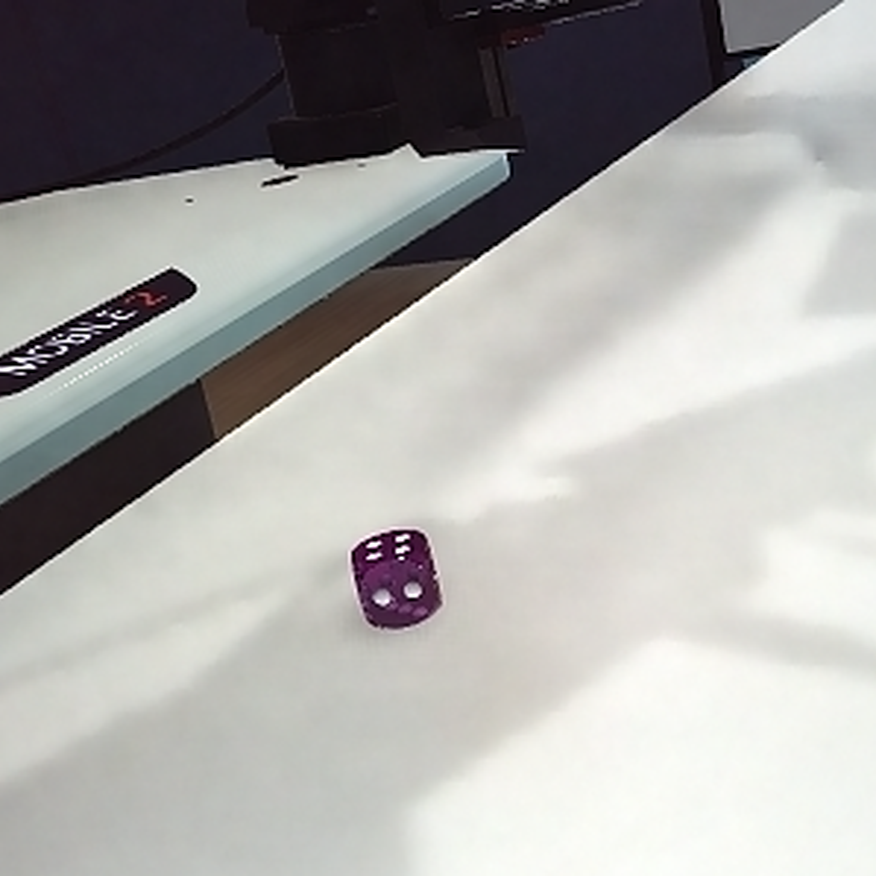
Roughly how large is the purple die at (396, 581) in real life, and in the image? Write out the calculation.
True size ≈ 1.6 cm
Opposite edges: (384, 533), (407, 626)
Size in pixels = √((407 - 384)² + (626 - 533)²) = 96 px
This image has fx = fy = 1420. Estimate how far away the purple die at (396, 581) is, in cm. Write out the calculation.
Depth = focal length · true size / size in pixels = 1420 · 1.6 / 96 = 23.7 cm
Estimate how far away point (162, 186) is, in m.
0.775
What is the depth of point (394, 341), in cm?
38.5
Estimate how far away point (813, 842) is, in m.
0.157
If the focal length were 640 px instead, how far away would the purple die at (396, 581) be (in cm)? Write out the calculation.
Depth = focal length · true size / size in pixels = 640 · 1.6 / 96 = 10.7 cm
